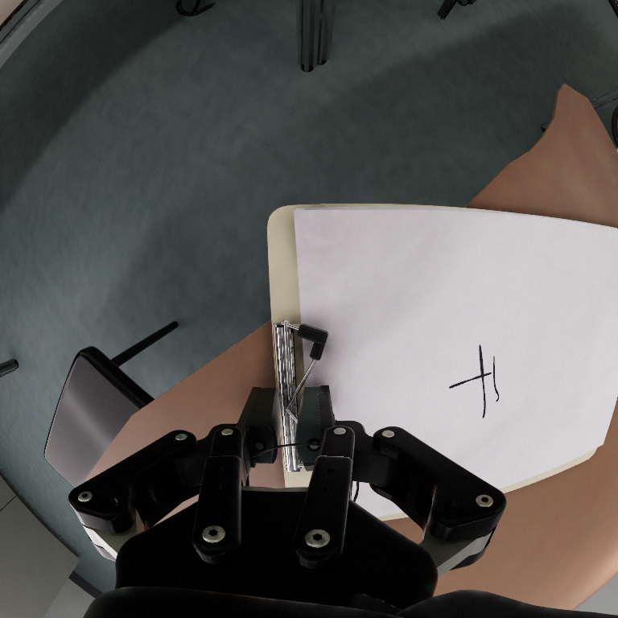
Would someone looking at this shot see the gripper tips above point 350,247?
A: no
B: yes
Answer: A
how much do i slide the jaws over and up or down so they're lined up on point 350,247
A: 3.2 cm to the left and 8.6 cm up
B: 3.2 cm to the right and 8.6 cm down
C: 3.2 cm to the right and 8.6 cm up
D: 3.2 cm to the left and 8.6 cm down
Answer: C
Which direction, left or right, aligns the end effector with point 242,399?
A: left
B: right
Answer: A
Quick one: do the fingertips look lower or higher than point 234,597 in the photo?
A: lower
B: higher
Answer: B
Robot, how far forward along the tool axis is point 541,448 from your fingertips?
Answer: 0.8 cm.
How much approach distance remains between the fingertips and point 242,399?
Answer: 1.2 cm.
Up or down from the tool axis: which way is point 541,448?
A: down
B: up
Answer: A
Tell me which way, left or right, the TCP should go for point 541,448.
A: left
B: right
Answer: B
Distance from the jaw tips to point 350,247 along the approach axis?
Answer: 0.5 cm.
